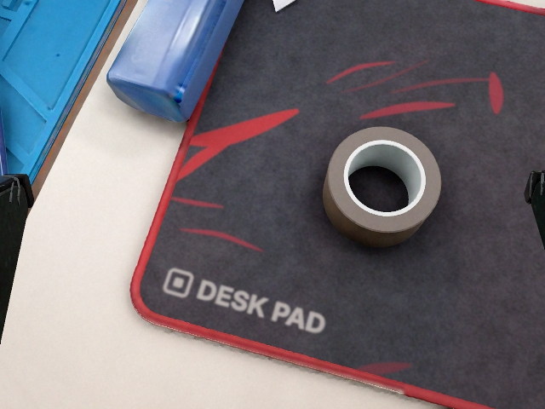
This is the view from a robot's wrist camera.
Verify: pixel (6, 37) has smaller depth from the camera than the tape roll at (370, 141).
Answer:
Nope
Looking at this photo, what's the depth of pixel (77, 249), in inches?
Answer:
Roughly 11.3 in
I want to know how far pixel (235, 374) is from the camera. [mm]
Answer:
Roughly 269 mm
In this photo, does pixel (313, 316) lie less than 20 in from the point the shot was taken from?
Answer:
Yep
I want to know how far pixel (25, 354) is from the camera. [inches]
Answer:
Roughly 10.6 in
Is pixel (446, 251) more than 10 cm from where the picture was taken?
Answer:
Yep
